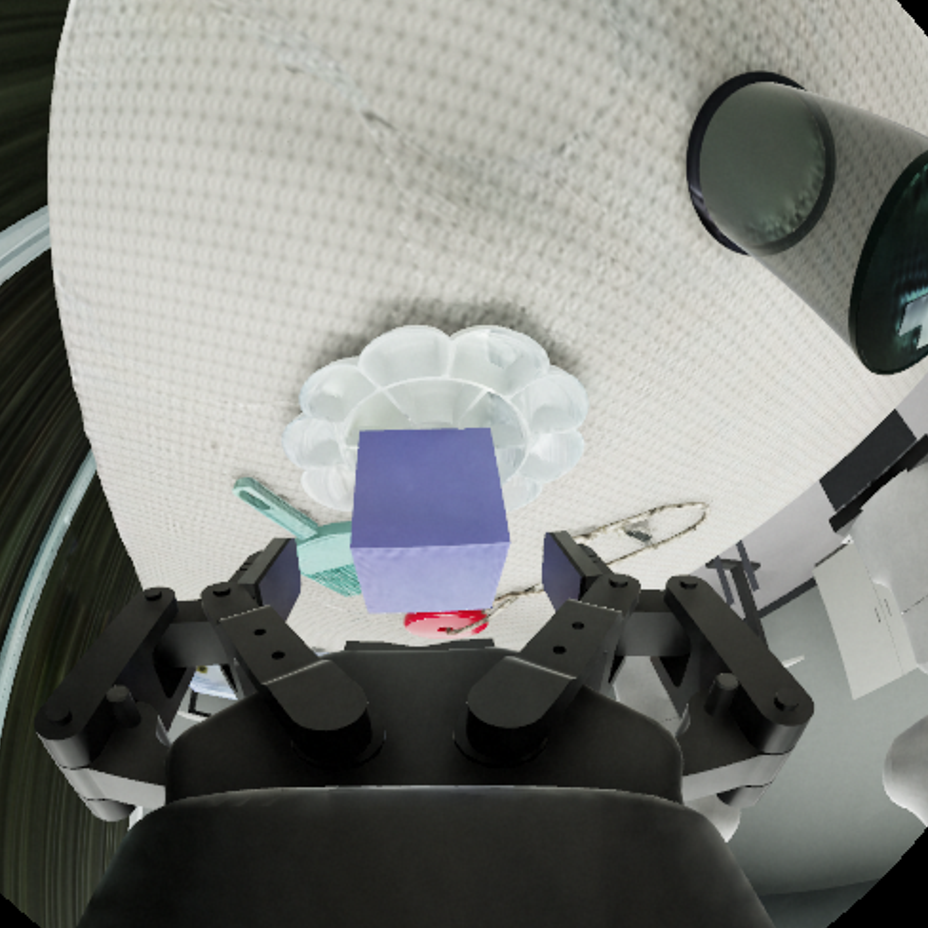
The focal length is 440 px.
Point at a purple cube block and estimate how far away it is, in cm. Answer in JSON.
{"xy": [404, 491], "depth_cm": 19.7}
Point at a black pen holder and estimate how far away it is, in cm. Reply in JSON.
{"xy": [889, 278], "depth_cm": 6.6}
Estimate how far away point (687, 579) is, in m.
0.094
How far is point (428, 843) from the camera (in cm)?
1.9
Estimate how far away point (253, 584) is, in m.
0.105
